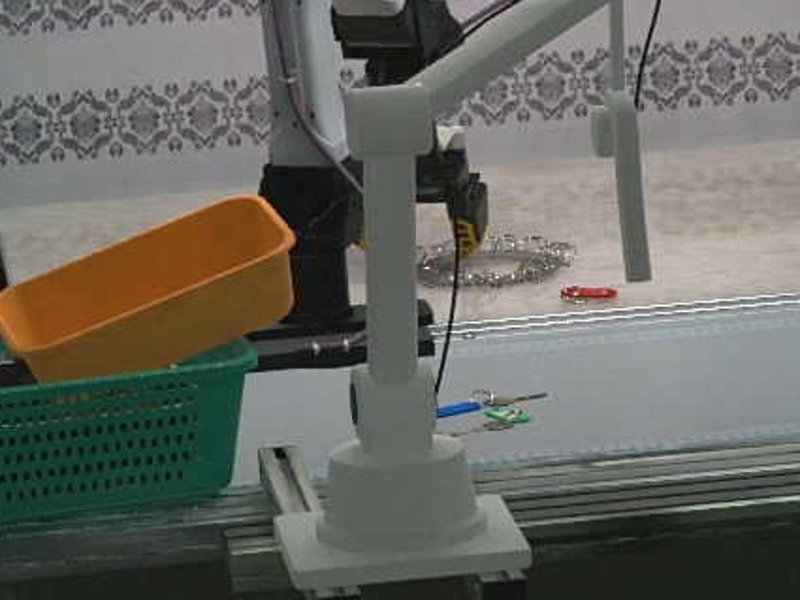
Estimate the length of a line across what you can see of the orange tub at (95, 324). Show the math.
Real size ≈ 22.7 cm
Opposite edges: (17, 355), (295, 241)
Size in pixels = √((295 - 17)² + (355 - 241)²) = 300 px
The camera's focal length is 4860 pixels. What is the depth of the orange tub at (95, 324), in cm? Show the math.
Distance = focal length × real size / size in pixels = 4860 × 22.7 / 300 = 367.7 cm
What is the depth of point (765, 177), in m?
4.79
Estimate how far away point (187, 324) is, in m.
3.69
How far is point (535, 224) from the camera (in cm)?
463.4
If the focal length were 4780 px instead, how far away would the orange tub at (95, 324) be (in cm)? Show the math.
Distance = focal length × real size / size in pixels = 4780 × 22.7 / 300 = 361.7 cm
